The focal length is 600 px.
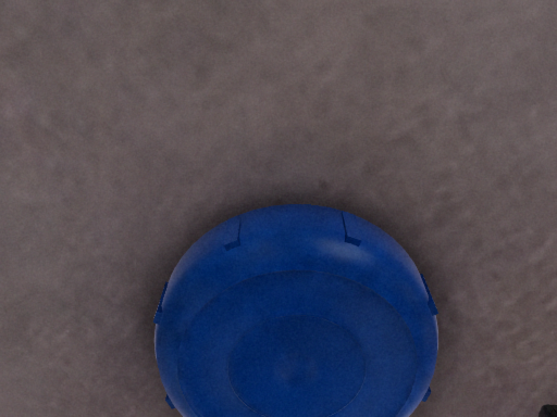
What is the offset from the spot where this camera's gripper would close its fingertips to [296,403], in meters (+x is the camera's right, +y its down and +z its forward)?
(0.002, -0.004, 0.009)

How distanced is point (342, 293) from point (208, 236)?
0.025m

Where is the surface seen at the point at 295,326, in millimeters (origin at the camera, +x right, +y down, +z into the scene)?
(3, 19, 96)

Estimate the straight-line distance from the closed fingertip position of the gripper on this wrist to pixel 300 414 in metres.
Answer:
0.011

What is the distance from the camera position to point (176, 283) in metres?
0.097

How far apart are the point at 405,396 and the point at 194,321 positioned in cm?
3.9

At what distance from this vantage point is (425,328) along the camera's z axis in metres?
0.098

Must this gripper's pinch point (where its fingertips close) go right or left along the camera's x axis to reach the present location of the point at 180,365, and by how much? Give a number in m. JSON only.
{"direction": "left", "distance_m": 0.017}

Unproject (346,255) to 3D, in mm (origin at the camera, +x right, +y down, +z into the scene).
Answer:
(10, 7, 92)

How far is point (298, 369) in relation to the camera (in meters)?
0.101

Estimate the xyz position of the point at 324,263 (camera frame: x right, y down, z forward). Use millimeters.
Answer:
(7, 8, 91)

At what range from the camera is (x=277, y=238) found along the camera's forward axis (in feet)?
0.302

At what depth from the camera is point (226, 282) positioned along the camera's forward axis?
9.2cm

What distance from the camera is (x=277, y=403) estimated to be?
0.339 feet

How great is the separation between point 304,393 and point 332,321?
0.052 feet

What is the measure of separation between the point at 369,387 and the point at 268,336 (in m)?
0.020

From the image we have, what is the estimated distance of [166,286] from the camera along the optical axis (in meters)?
0.105

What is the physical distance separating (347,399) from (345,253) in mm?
28

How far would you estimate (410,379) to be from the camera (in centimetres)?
10.1

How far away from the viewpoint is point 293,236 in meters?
0.092
